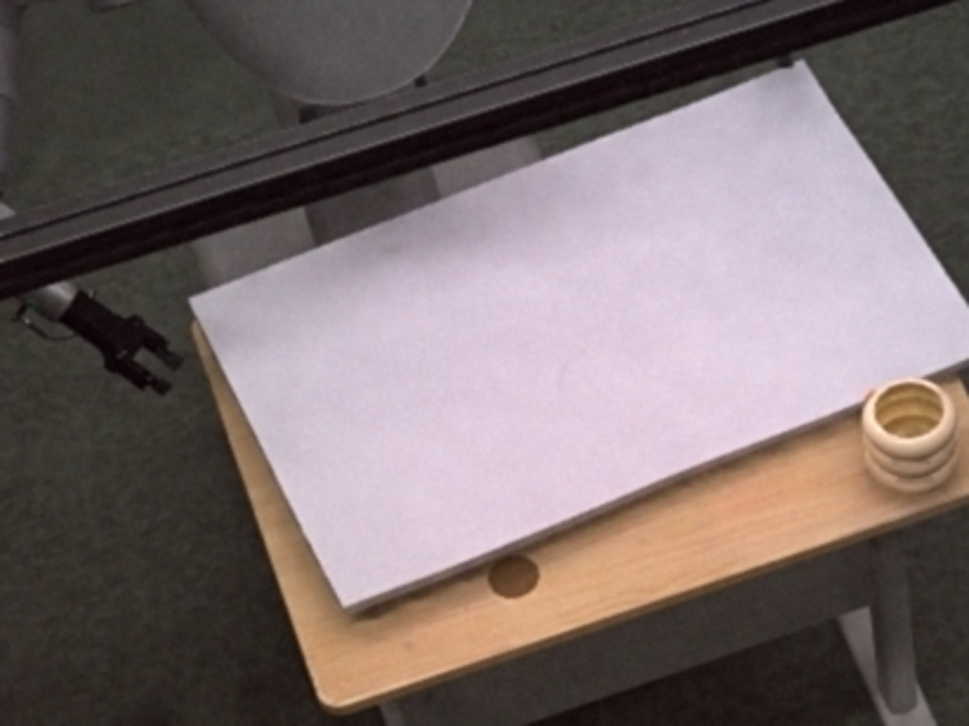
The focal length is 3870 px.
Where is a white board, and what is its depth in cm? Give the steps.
Position in the image: (477, 364)
Endpoints: (264, 459), (900, 204)
Span in pixels = sqrt((900 - 264)^2 + (459 - 204)^2) = 685 px
True span: about 79.7 cm
Depth = focal length * true span / span in pixels = 3870 * 79.7 / 685 = 450.3 cm
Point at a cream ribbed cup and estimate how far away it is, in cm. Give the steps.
Position in the image: (897, 411)
Endpoints: (911, 377), (911, 494)
Span in pixels = 494 - 377 = 117 px
True span: about 12.9 cm
Depth = focal length * true span / span in pixels = 3870 * 12.9 / 117 = 426.7 cm
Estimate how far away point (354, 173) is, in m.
2.71
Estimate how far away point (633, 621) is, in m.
4.49
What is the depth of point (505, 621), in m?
4.22
